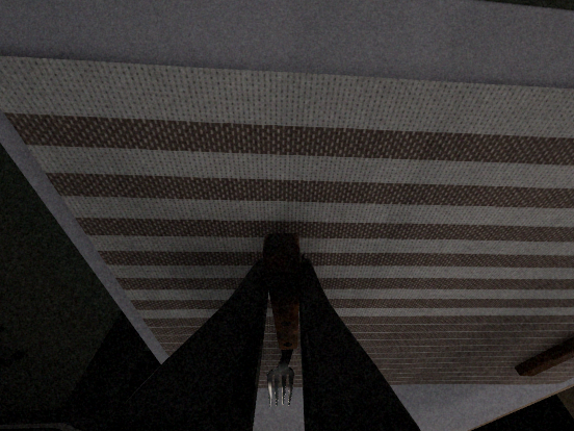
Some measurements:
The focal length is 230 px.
- Need depth of the spot at pixel (491, 321) from the camera. Report lengths in m. Number only.
= 0.17
- Need depth of the spot at pixel (230, 4) from the camera. Report lengths in m. Number only.
= 0.07
- Need depth of the fork at (279, 272) from the camera. Report lengths in m. Number only.
= 0.09
- Need depth of the spot at pixel (327, 378) from the camera. Report lengths in m. Number only.
= 0.05
- Need depth of the spot at pixel (196, 120) from the camera. Report lengths in m. Number only.
= 0.09
- Need depth of the spot at pixel (475, 98) from the camera. Report lengths in m. Number only.
= 0.08
